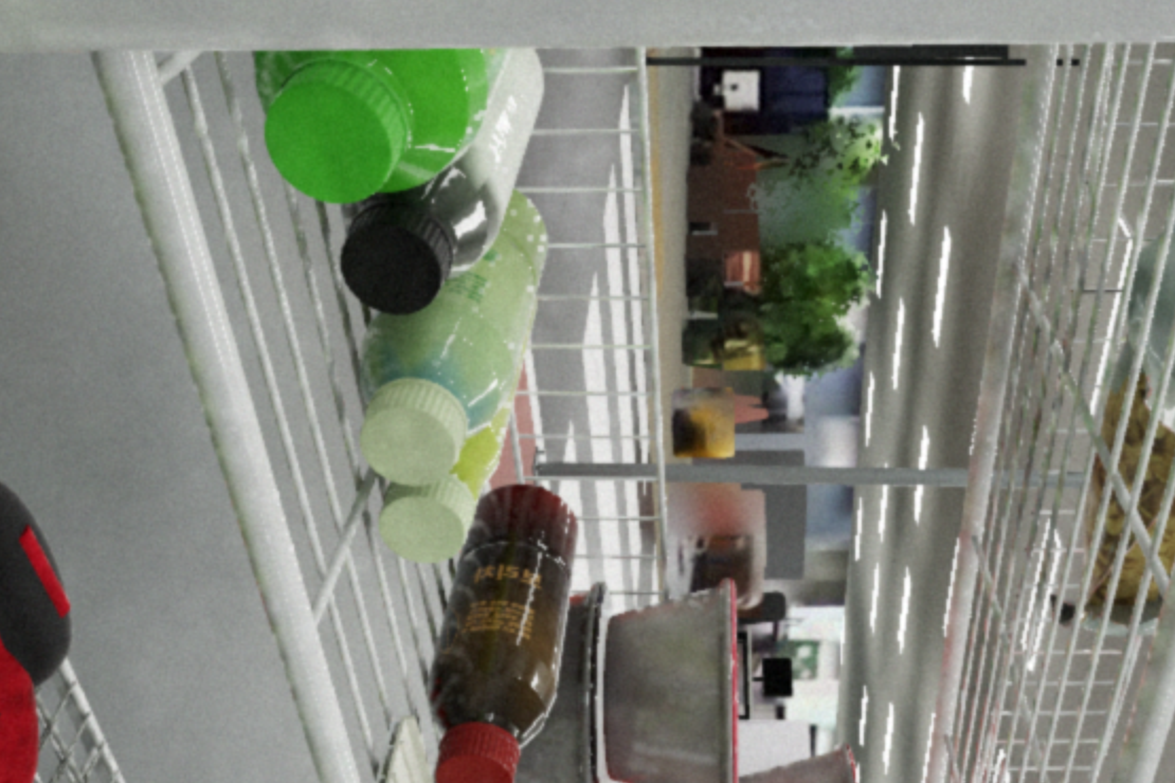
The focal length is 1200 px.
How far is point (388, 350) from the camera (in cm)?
39.4
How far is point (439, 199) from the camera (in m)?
0.374
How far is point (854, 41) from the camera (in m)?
0.255
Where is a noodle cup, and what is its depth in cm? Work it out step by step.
Pixel: (676, 657)
Opposite edges: (603, 697), (736, 697)
Size in the image = 736 - 603 = 133 px
True size: about 6.7 cm
Depth = focal length * true size / size in the image = 1200 * 6.7 / 133 = 60.5 cm
